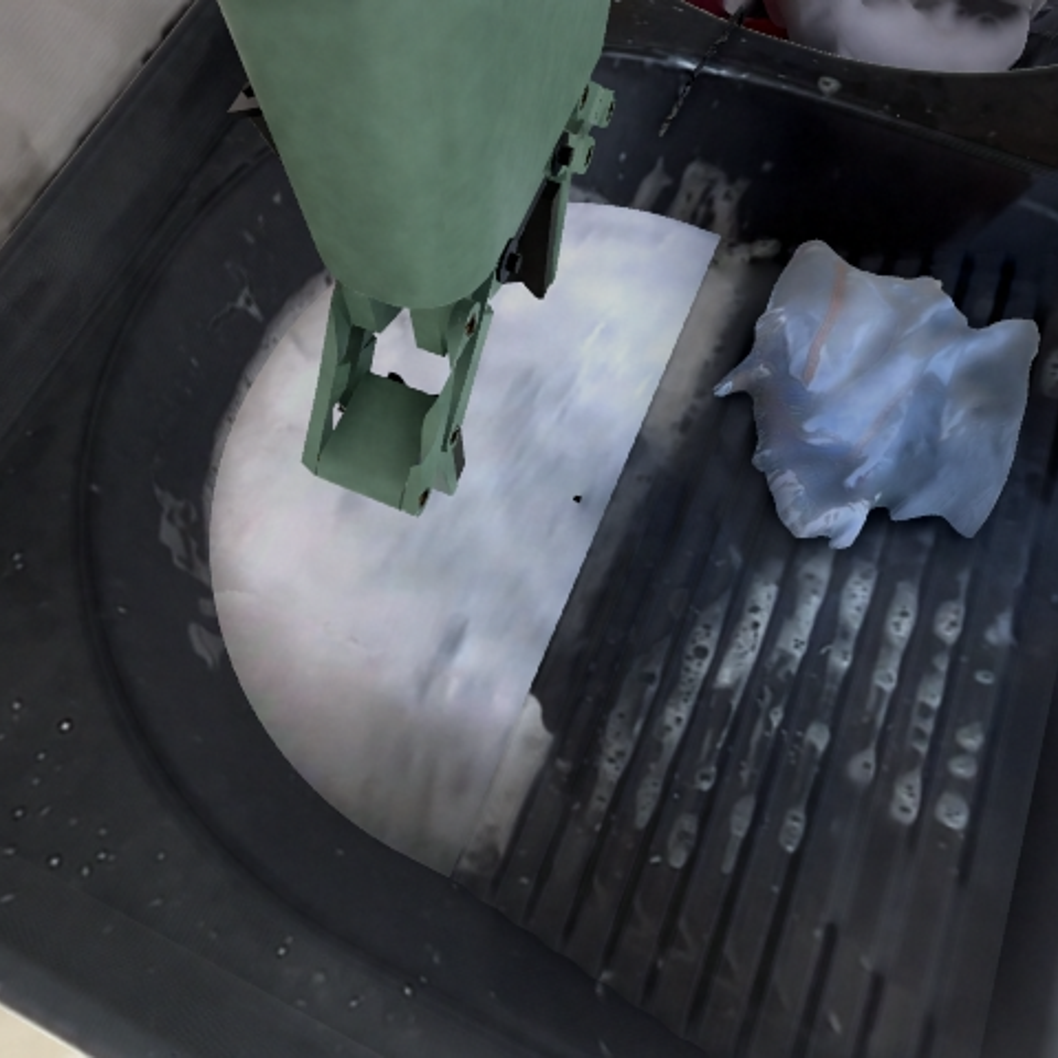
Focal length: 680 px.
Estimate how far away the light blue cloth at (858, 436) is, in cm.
36.8
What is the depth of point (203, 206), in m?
0.349
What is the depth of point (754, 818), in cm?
31.3
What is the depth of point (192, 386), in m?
0.376
